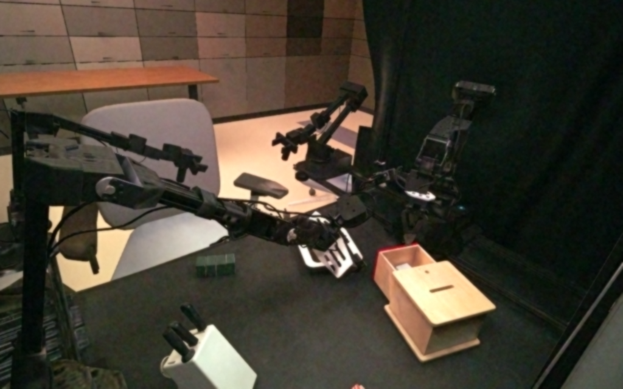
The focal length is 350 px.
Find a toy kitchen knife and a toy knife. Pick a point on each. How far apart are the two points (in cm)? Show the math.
Toy kitchen knife: pixel (192, 340), depth ≈ 53.4 cm
Toy knife: pixel (196, 319), depth ≈ 55.7 cm
Gap across the image ≈ 2.4 cm
Depth gap = 55.7 - 53.4 = 2.3 cm
Total distance = √(gap across the image² + depth gap²) = √(2.4² + 2.3²) = 3.3 cm
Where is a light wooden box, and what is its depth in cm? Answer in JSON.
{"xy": [429, 319], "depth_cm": 64.4}
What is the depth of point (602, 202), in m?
0.810
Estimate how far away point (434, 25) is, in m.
1.017
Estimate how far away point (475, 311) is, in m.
0.668
